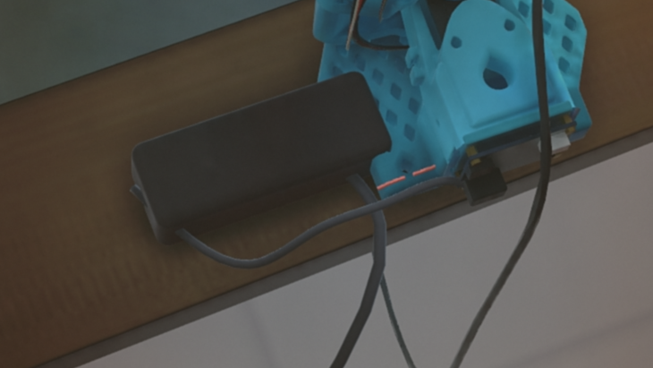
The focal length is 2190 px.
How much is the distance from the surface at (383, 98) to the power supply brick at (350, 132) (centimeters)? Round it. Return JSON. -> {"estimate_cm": 2}
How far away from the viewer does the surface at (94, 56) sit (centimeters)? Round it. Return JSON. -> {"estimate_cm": 87}
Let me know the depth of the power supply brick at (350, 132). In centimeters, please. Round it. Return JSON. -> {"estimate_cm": 83}
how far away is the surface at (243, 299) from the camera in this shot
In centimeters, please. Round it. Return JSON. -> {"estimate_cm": 86}
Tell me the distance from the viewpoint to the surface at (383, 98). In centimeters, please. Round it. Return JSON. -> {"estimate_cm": 84}
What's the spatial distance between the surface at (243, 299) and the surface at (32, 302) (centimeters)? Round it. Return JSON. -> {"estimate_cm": 8}
